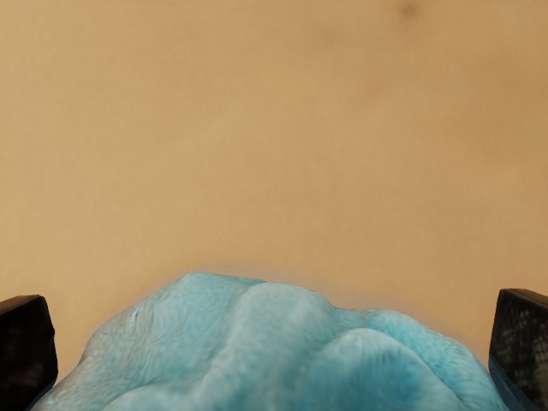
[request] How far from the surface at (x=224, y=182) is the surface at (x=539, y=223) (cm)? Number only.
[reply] 11.5
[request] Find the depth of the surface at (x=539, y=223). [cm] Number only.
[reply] 14.1
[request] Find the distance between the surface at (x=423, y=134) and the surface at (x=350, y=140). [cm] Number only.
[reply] 2.7
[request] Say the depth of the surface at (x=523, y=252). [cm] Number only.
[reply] 14.0
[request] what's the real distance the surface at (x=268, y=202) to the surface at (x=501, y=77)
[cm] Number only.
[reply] 9.9
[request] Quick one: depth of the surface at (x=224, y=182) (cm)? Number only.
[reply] 14.3
